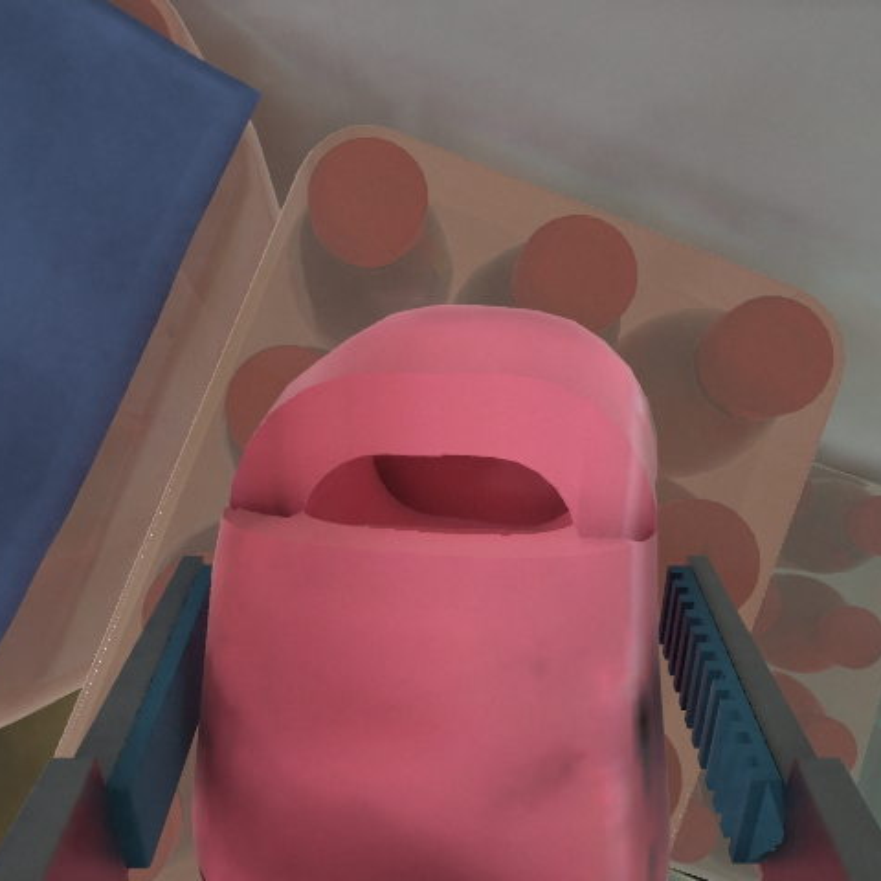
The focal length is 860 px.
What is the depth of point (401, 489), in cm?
19.2
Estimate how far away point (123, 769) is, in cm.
11.0
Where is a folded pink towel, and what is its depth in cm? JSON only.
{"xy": [434, 507], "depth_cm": 19.2}
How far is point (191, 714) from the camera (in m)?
0.134
